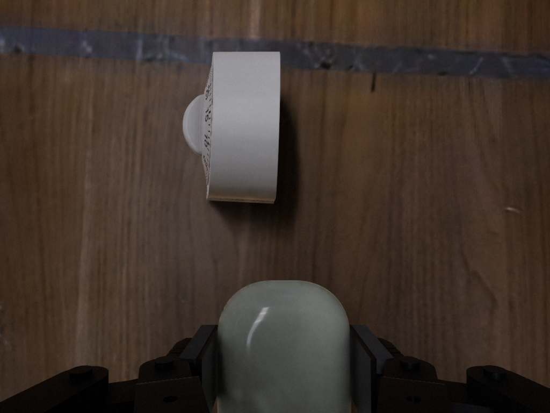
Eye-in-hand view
The distance from the camera to the surface at (494, 349) is 0.259 meters.
The camera sees the surface at (455, 27) at a depth of 0.268 meters.
Measured in 3D, the distance from the surface at (441, 299) to the white timer seen at (247, 171) is 0.166 meters.
A string stretched from the surface at (494, 349) to the surface at (374, 161) would measure 0.150 meters.
Subtracting the depth of the white timer seen at (247, 171) from that of the surface at (310, 14) gives 0.081 meters.
